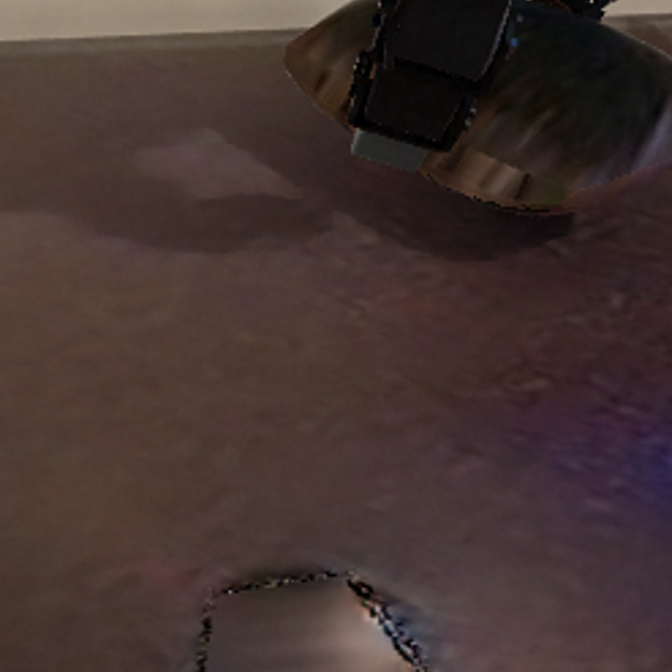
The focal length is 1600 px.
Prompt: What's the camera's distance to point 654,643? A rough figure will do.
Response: Around 15 inches

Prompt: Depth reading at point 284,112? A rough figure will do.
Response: Around 23 inches

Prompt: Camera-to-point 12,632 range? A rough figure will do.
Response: Around 15 inches

